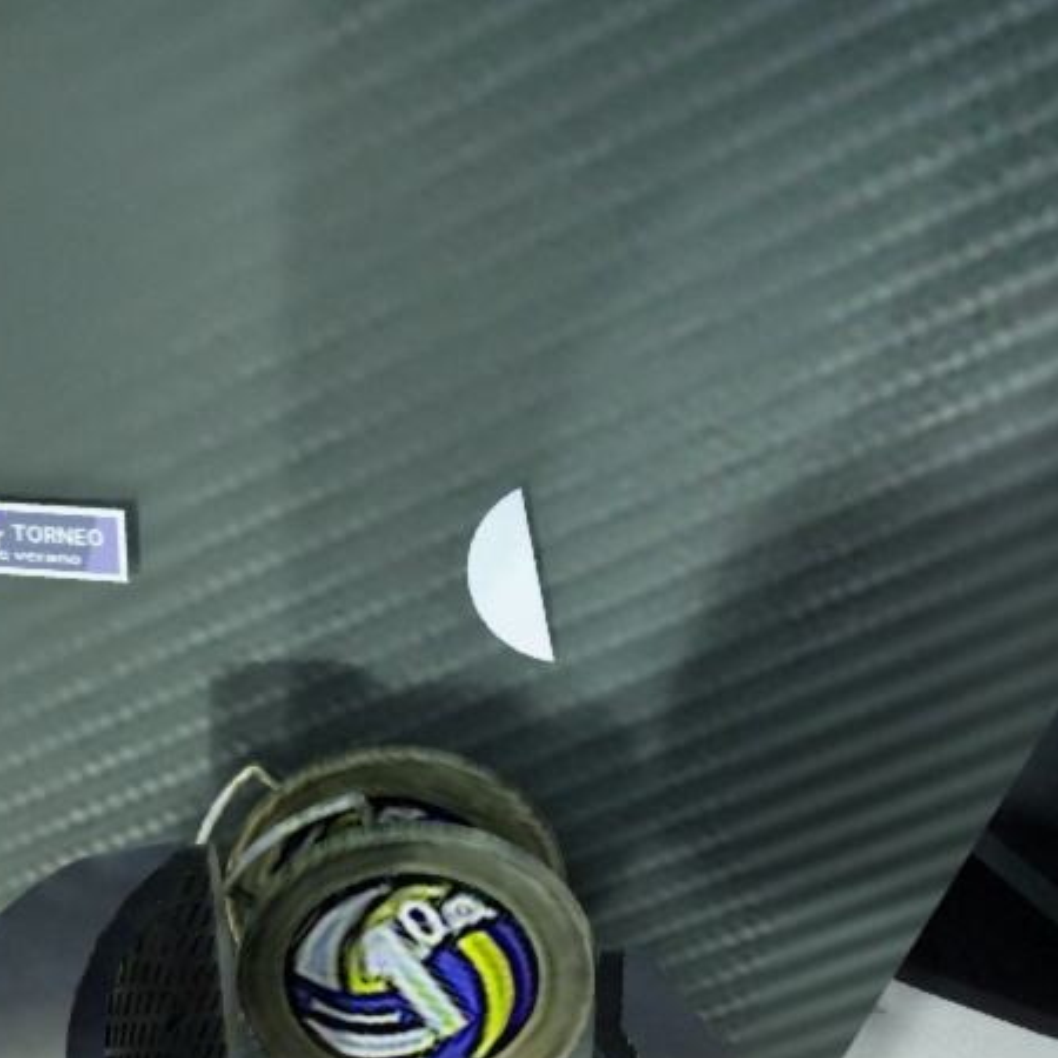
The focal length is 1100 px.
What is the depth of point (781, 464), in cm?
11.2
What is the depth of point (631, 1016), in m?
0.10
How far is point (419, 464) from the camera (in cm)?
11.2
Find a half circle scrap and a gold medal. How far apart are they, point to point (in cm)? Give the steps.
Half circle scrap: at (494, 544), depth: about 11.2 cm
Gold medal: at (487, 946), depth: about 11.7 cm
Difference in the image plane: about 4.3 cm
Depth difference = 11.7 - 11.2 = 0.5 cm
Distance = sqrt(difference in the image plane^2 + depth difference^2) = sqrt(4.3^2 + 0.5^2) = 4.3 cm
